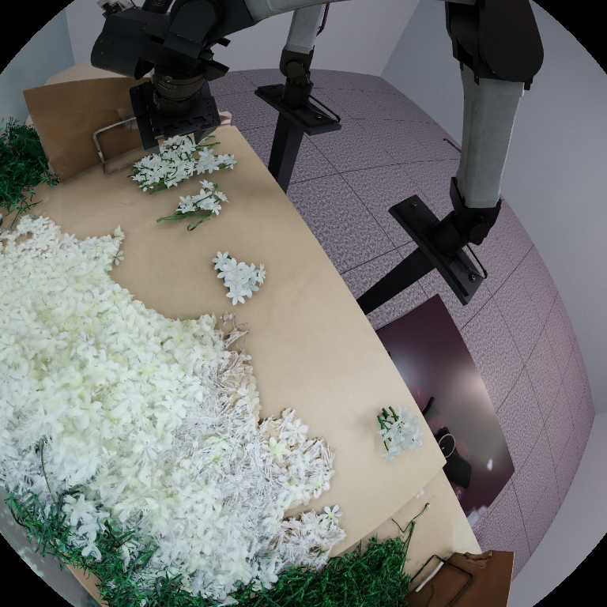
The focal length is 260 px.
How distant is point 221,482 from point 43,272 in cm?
34.4

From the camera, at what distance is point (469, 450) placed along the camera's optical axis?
0.625m

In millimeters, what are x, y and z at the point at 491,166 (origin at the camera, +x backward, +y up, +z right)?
(-230, 166, 228)

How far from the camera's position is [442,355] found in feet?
2.348

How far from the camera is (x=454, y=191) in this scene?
328 mm

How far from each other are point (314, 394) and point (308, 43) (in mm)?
615

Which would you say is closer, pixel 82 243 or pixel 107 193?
pixel 82 243

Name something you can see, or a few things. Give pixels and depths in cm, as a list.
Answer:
- brown board (99,103): 23.7 cm
- white flower sprigs (390,431): 26.7 cm

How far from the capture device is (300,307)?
0.345 m

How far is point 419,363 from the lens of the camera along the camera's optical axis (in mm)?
687

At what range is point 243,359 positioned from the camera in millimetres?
300

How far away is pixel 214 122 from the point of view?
28.6 centimetres

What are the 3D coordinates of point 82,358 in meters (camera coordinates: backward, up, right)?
(-0.181, -0.051, -0.207)

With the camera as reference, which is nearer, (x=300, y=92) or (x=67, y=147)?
(x=67, y=147)

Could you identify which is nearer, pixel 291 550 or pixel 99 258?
pixel 291 550

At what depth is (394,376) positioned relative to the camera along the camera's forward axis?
0.344 meters

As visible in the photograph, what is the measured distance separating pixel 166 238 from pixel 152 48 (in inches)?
9.98

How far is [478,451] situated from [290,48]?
1190 mm
